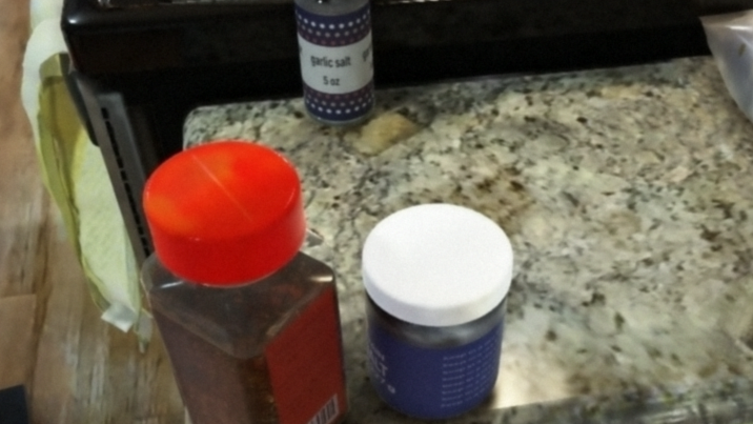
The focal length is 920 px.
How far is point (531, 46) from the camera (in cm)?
62.2
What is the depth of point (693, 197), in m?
0.553
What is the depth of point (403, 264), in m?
0.391
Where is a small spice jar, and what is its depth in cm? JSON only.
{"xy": [334, 77], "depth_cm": 55.5}
